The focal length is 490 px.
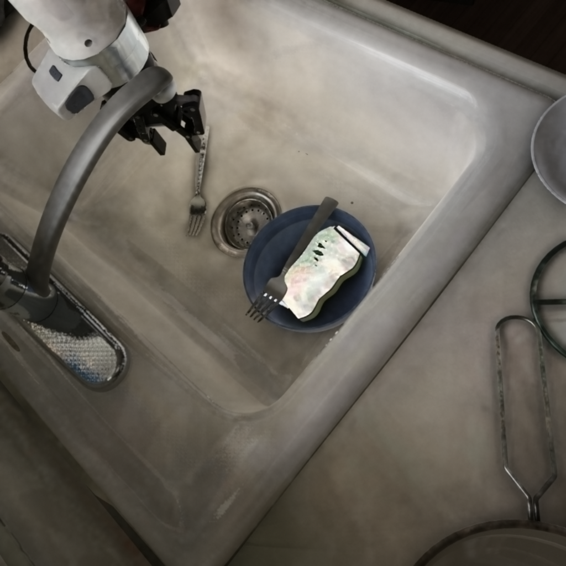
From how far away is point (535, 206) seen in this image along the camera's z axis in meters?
0.446

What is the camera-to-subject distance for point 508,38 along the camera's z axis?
1.567 metres

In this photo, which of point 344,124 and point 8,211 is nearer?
point 8,211

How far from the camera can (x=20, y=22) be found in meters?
0.714

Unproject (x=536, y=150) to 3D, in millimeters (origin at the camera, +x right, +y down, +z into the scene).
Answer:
(225, -117, 432)

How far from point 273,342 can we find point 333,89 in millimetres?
339

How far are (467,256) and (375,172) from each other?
281mm

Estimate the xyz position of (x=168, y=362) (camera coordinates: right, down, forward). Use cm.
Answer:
(-11.3, 7.9, 48.0)

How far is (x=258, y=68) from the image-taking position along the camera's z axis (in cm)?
71.5

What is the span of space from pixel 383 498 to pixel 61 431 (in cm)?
30.6

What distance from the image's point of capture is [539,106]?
18.08 inches

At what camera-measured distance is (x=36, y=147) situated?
2.307 ft

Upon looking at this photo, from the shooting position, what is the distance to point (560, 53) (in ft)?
4.945

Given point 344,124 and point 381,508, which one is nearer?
point 381,508

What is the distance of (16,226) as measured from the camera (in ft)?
1.897

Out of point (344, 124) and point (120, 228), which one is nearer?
point (344, 124)

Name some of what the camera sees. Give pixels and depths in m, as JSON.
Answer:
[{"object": "fork", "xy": [195, 210], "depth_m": 0.756}, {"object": "sieve", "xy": [500, 540], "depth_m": 0.361}, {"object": "faucet spout", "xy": [59, 214], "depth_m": 0.429}, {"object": "sponge", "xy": [321, 254], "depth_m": 0.634}, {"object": "wire holder", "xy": [536, 273], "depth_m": 0.421}]

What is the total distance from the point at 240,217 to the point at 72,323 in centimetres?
34.6
